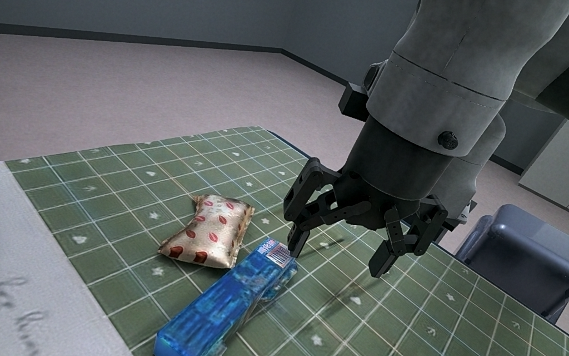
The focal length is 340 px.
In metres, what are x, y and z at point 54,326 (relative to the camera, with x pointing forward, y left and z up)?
(0.336, 0.230, -0.149)

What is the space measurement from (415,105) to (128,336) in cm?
35.2

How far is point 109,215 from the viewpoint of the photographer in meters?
0.480

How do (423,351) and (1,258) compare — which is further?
(423,351)

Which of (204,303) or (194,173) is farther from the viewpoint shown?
(194,173)

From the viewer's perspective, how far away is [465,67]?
0.209 m

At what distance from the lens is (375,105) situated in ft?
0.832

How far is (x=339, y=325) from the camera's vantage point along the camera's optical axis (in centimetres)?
44.1

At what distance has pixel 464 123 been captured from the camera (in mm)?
225

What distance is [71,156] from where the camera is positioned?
563mm

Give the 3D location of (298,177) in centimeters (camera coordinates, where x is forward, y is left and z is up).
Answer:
(30.8, -1.3, 0.0)

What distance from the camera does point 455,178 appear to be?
0.722m

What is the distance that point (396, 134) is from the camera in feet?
0.815

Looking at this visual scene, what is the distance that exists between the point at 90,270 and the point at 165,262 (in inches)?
3.39

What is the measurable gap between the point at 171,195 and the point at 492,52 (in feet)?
1.587

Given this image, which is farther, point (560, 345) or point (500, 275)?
point (500, 275)

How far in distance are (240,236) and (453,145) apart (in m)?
0.349
